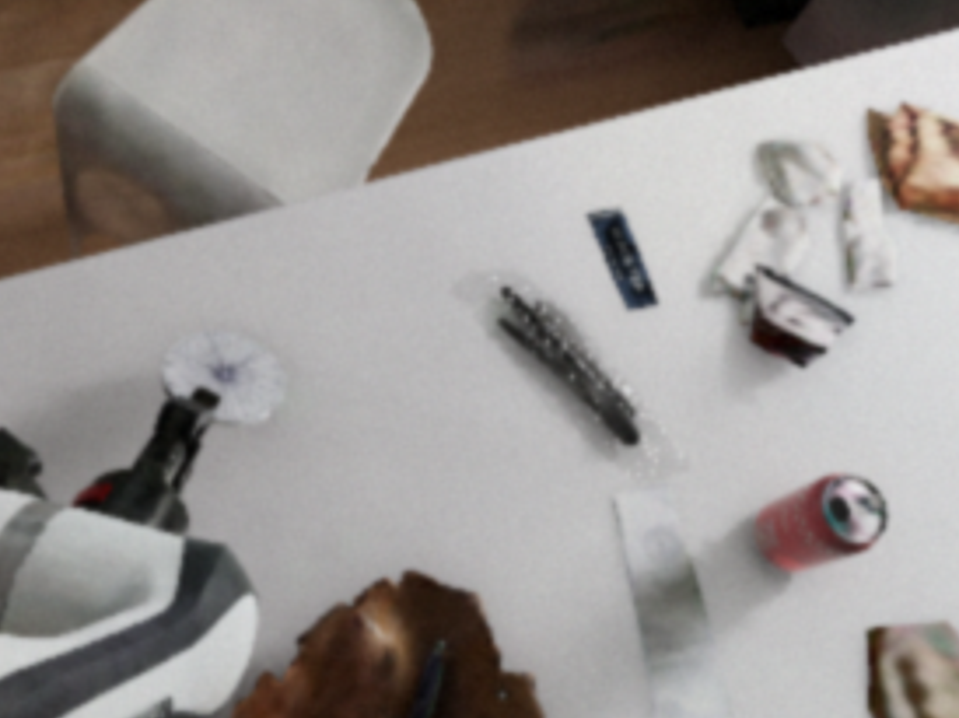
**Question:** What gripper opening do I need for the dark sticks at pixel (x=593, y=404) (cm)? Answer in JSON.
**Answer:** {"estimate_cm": 7.2}

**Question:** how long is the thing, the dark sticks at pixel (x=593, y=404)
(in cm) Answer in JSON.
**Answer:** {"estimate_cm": 25.5}

